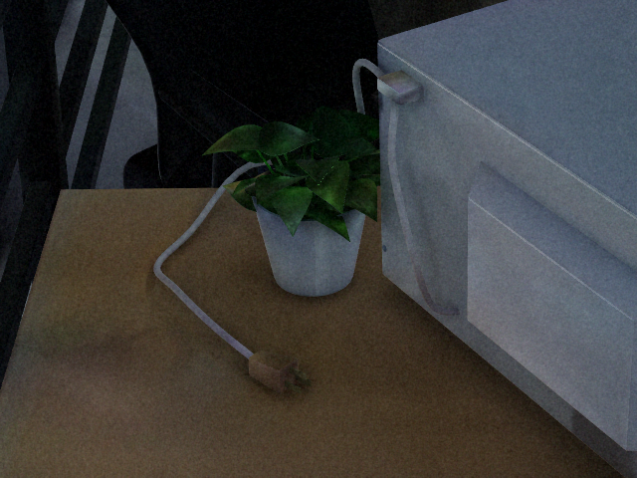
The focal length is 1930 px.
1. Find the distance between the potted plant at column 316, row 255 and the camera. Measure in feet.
About 5.9 feet.
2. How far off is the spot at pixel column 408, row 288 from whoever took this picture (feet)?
The camera is 5.9 feet from the spot at pixel column 408, row 288.
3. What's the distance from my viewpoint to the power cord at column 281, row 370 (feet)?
5.5 feet from the camera.
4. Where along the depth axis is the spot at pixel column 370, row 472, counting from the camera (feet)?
I'd say 5.3 feet.
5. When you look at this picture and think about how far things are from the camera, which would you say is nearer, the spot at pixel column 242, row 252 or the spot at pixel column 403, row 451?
I'd say the spot at pixel column 403, row 451.
